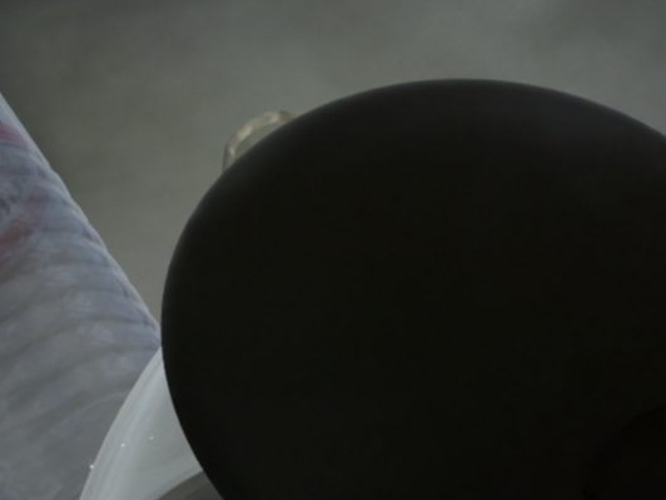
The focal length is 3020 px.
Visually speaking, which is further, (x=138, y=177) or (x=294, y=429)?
(x=138, y=177)

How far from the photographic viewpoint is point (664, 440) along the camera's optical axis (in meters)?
0.499

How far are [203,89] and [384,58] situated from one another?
51mm

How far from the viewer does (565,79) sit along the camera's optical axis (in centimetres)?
82.6

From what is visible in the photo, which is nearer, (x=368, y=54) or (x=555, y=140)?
(x=555, y=140)

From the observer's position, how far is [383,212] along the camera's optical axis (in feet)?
1.702

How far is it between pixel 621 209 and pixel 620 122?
32mm

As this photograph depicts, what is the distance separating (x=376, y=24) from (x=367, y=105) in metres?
0.287

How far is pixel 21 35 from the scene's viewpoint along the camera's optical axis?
2.681 ft

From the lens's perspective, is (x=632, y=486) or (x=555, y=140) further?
(x=555, y=140)

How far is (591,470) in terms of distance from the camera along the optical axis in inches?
19.56

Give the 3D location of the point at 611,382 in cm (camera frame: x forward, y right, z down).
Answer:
(50.2, 4.6, 2.2)

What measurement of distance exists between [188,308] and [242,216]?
2.0 centimetres

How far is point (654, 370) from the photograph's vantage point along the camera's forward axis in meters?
0.506

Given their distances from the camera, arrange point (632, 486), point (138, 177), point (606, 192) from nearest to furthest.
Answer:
point (632, 486), point (606, 192), point (138, 177)

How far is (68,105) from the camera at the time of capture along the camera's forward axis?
2.640ft

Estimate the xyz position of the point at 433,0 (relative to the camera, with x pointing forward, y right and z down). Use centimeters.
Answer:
(83.8, 2.8, -6.9)

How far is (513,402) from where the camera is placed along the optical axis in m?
0.498

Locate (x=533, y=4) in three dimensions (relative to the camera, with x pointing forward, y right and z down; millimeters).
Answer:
(841, 56, -68)

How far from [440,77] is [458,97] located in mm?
275

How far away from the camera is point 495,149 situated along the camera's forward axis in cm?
53.0

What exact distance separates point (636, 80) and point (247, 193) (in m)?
0.314

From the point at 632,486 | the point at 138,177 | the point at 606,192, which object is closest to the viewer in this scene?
the point at 632,486
